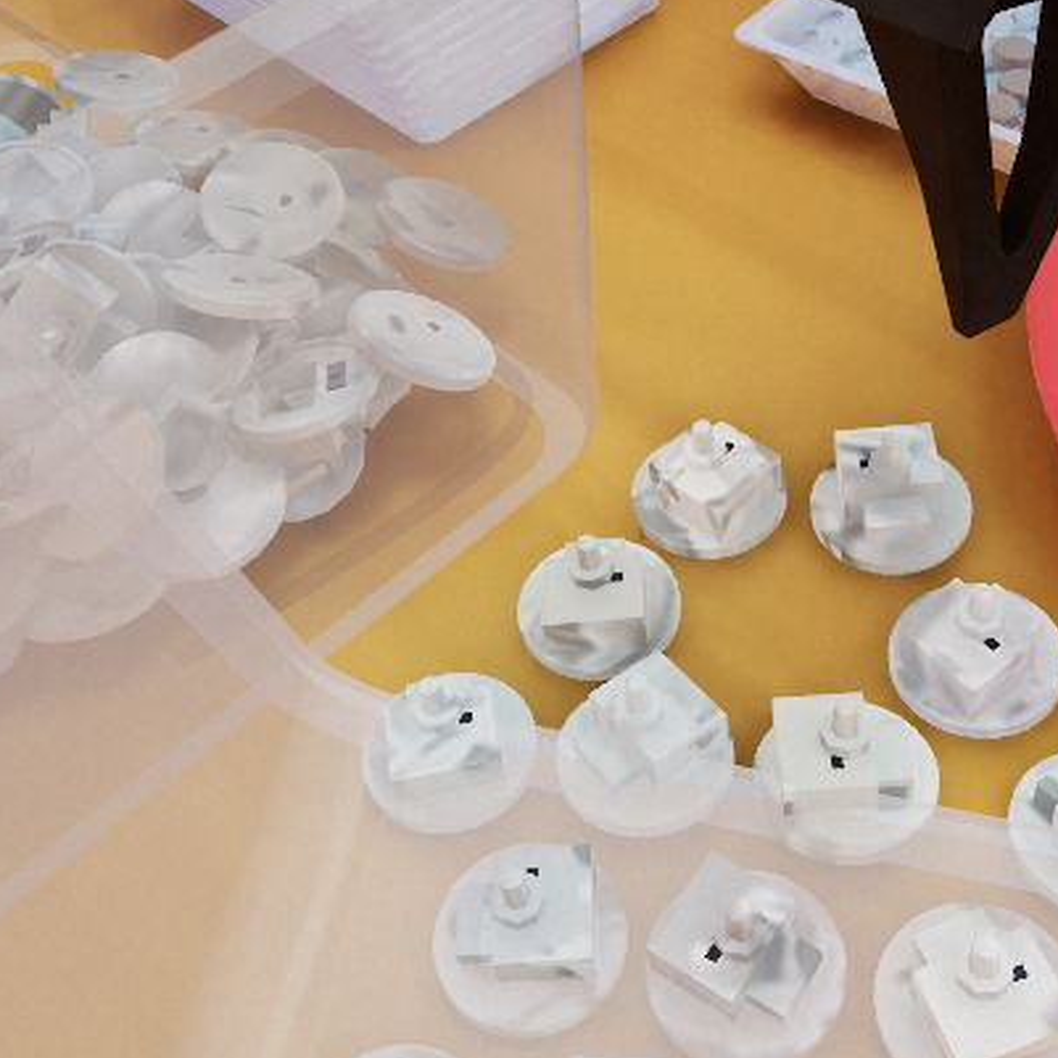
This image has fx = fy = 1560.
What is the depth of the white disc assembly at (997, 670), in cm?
27.9
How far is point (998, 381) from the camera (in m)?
0.343
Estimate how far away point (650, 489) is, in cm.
32.8
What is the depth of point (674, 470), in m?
0.318
